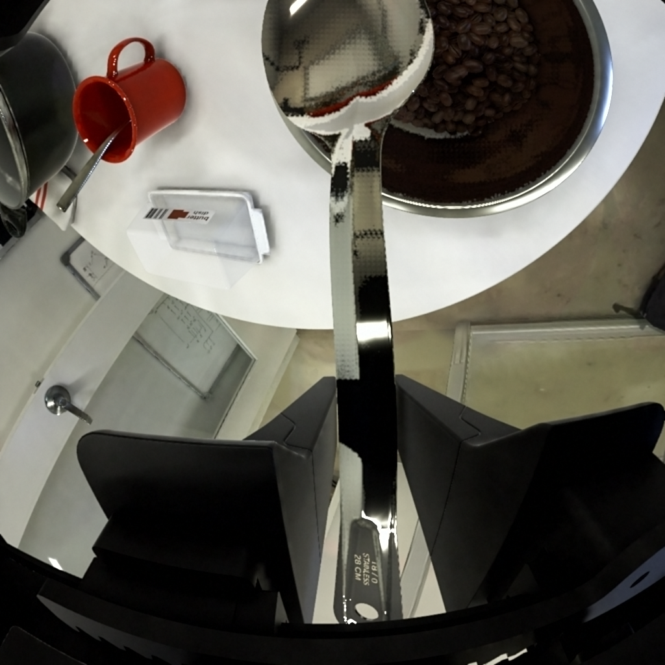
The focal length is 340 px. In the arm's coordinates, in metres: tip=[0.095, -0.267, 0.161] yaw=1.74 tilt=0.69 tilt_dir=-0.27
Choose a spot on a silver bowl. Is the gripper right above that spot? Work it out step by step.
Silver bowl: pixel (475, 170)
Going straight down, the gripper lands at: (427, 155)
Error right in the image ≈ 0.035 m
Error up in the image ≈ 0.002 m
Image right, in the arm's axes = (cos(yaw), sin(yaw)) = (cos(1.74), sin(1.74)) = (-0.168, 0.986)
Image up, in the arm's axes = (-sin(yaw), cos(yaw)) = (-0.986, -0.168)
Move = error right × image right + error up × image up = 0.035 × (-0.168, 0.986) + 0.002 × (-0.986, -0.168) = (-0.008, 0.034) m
New position = tip + move = (0.095, -0.267) + (-0.008, 0.034) = (0.087, -0.233) m
Length of the move = √((-0.008)² + 0.034²) = 0.035 m
Lined up (within 0.02 m)? 0.035 ≥ 0.02, so no
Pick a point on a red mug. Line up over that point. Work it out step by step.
Red mug: pixel (121, 89)
Going straight down, the gripper lands at: (427, 155)
Error right in the image ≈ -0.232 m
Error up in the image ≈ 0.071 m
Image right, in the arm's axes = (cos(yaw), sin(yaw)) = (cos(1.74), sin(1.74)) = (-0.168, 0.986)
Image up, in the arm's axes = (-sin(yaw), cos(yaw)) = (-0.986, -0.168)
Move = error right × image right + error up × image up = -0.232 × (-0.168, 0.986) + 0.071 × (-0.986, -0.168) = (-0.031, -0.241) m
New position = tip + move = (0.095, -0.267) + (-0.031, -0.241) = (0.064, -0.508) m
Length of the move = √((-0.031)² + (-0.241)²) = 0.243 m
Already lined up (within 0.02 m)? 0.243 ≥ 0.02, so no
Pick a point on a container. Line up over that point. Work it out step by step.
Container: pixel (183, 250)
Going straight down, the gripper lands at: (427, 155)
Error right in the image ≈ -0.224 m
Error up in the image ≈ -0.106 m
Image right, in the arm's axes = (cos(yaw), sin(yaw)) = (cos(1.74), sin(1.74)) = (-0.168, 0.986)
Image up, in the arm's axes = (-sin(yaw), cos(yaw)) = (-0.986, -0.168)
Move = error right × image right + error up × image up = -0.224 × (-0.168, 0.986) + (-0.106) × (-0.986, -0.168) = (0.142, -0.203) m
New position = tip + move = (0.095, -0.267) + (0.142, -0.203) = (0.237, -0.470) m
Length of the move = √(0.142² + (-0.203)²) = 0.248 m
Already lined up (within 0.02 m)? 0.248 ≥ 0.02, so no
